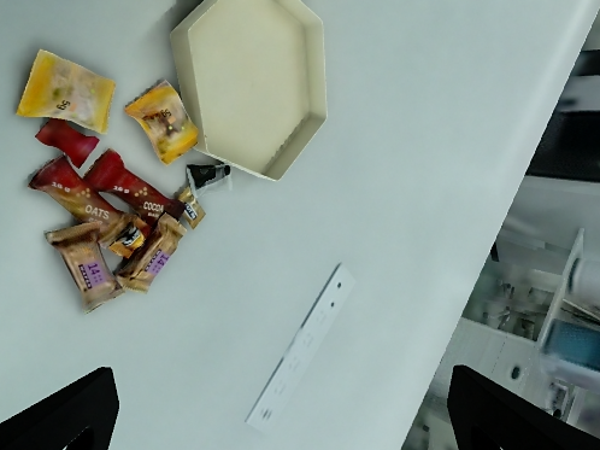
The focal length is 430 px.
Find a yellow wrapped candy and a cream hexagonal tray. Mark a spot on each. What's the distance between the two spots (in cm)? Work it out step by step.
Yellow wrapped candy: at (174, 141), depth: about 42.7 cm
Cream hexagonal tray: at (256, 77), depth: about 50.6 cm
Offset across the image: about 11.9 cm
Depth offset = 50.6 - 42.7 = 7.9 cm
Straight-line distance = sqrt(offset across the image^2 + depth offset^2) = sqrt(11.9^2 + 7.9^2) = 14.3 cm
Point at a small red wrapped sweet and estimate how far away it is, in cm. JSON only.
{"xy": [56, 129], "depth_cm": 35.9}
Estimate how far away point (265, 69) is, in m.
0.514
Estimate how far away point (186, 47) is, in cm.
40.7
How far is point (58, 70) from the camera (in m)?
0.336
